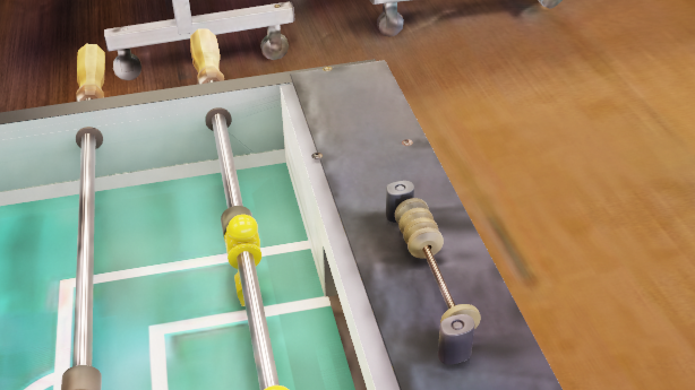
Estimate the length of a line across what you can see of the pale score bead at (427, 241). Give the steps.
Actual size ≈ 3.0 cm
Opposite edges: (407, 247), (442, 237)
Size in the image = √((442 - 407)² + (247 - 237)²) = 36 px
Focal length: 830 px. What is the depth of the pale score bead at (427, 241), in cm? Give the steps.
Distance from the camera = focal length × actual size / size in the image = 830 × 3.0 / 36 = 69.2 cm
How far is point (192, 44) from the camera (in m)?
1.09
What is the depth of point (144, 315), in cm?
83.8
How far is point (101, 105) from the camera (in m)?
0.94
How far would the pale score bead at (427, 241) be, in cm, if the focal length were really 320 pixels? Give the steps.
Distance from the camera = focal length × actual size / size in the image = 320 × 3.0 / 36 = 26.7 cm
